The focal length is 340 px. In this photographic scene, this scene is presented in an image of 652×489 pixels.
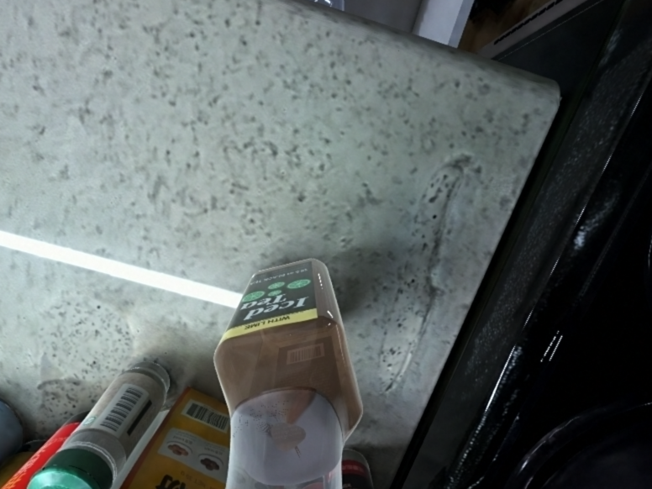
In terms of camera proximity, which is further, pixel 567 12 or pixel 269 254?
pixel 567 12

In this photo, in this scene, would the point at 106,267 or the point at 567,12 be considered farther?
the point at 567,12

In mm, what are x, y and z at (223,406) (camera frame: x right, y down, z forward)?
(-93, 145, 284)

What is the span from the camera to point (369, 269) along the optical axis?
10.76 inches

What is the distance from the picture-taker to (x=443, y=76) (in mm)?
250

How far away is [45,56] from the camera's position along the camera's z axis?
0.742 feet

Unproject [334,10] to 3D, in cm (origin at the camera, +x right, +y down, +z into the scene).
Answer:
(0.4, -15.7, 24.2)

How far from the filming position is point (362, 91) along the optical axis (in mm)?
248

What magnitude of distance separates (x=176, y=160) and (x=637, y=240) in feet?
1.028

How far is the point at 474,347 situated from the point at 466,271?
0.059m

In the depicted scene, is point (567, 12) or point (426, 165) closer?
point (426, 165)

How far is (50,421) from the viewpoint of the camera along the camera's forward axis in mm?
279

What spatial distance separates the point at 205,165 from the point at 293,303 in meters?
0.138

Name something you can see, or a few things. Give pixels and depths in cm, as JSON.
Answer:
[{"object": "small spice jar", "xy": [126, 394], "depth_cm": 22.7}, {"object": "brown bottle", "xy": [284, 398], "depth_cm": 11.6}]

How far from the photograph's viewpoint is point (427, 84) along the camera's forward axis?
0.250 meters

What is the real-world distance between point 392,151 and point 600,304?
0.570ft

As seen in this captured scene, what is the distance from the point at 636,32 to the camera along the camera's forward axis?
0.725 ft

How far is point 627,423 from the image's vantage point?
0.294 metres
